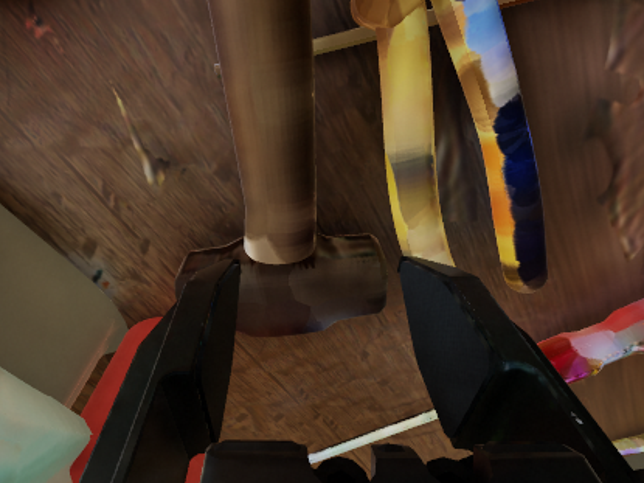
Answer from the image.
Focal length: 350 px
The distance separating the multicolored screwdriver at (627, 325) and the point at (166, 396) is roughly 21.8 cm.
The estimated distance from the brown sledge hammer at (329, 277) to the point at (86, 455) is 10.7 cm.
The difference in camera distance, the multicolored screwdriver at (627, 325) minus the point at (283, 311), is 4.3 cm.
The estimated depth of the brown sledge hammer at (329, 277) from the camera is 13.5 cm.
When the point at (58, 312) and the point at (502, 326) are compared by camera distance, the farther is the point at (58, 312).
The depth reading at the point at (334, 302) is 14.0 cm.
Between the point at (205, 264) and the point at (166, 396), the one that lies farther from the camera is the point at (205, 264).
